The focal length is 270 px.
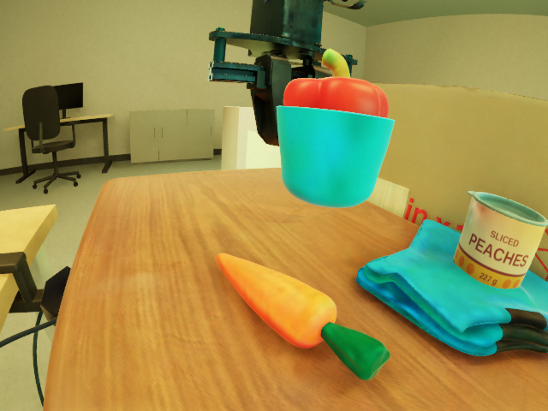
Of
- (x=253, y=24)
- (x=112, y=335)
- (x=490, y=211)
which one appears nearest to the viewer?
(x=112, y=335)

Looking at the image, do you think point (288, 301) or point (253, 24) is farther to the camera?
point (253, 24)

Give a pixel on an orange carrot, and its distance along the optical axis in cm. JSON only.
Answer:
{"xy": [317, 319], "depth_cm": 10.8}

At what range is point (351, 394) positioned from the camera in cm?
9.2

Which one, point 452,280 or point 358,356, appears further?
point 452,280

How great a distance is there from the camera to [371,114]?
0.320 ft

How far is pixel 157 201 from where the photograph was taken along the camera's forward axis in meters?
0.285

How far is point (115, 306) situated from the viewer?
0.129m

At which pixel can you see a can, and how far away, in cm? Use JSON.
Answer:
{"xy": [497, 250], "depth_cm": 12.9}

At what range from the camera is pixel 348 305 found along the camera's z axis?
15.0 centimetres

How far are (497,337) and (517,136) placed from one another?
0.617 ft

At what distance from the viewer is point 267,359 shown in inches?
4.36

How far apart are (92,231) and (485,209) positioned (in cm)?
30.6

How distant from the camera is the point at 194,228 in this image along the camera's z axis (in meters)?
0.232

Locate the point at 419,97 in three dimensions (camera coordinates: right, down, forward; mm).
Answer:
(172, -128, 270)

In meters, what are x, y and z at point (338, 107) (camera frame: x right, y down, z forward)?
(0.024, -0.037, 0.096)

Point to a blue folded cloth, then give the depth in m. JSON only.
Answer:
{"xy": [473, 324], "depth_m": 0.107}

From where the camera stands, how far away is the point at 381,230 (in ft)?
0.834

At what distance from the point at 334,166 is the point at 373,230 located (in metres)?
0.171

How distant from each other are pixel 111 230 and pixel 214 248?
10.0 cm
